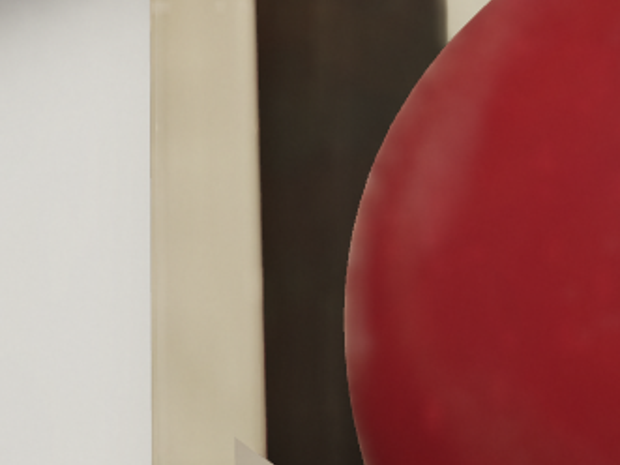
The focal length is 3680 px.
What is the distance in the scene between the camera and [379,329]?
0.291 metres

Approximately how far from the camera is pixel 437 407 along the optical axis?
284mm

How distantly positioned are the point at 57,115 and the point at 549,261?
10.4 cm

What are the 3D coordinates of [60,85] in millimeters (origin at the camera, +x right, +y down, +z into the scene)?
(-25, -15, 372)

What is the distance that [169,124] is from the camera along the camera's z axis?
30.4 cm

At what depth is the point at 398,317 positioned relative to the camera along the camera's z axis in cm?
28.8

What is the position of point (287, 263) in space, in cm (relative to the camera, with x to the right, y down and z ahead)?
(-0.2, 0.3, 35.5)

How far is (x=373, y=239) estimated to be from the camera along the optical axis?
0.294 meters

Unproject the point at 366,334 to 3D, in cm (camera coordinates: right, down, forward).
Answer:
(0.4, 0.8, 29.3)

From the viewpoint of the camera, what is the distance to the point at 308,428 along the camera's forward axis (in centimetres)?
34.5

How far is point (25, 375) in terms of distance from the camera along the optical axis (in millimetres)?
352

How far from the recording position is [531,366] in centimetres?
27.6

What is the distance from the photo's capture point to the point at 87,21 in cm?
37.6
